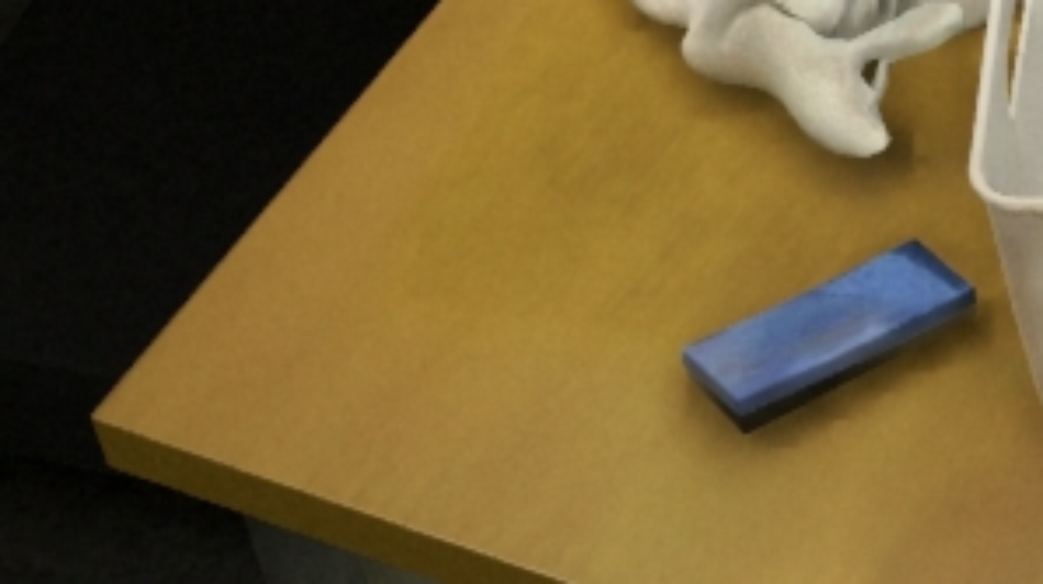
depth reading for the blue rectangular block near (754, 382)	2.6 m.
